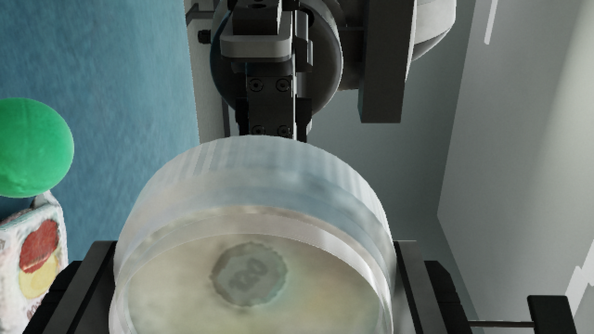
[request] How far does the point at (x=329, y=61) lie from the point of view of this shot in centimetres? Round it. Number only.
[reply] 27
[request] Which is at a greater distance from the camera, the point at (x=154, y=218) or the point at (x=367, y=95)?
[reply] point at (x=367, y=95)
[request] Quick one: depth of the point at (x=200, y=302) in centimetres? Round it. Number only.
[reply] 12
[request] If you stretched a string from the point at (x=200, y=302) straight to the point at (x=329, y=61), how long would it be in centimetres? Round it. Number only.
[reply] 18
[request] Estimate the real-world distance between the point at (x=385, y=232) and the point at (x=439, y=278). (in centimetres) Round it. Number only.
[reply] 2
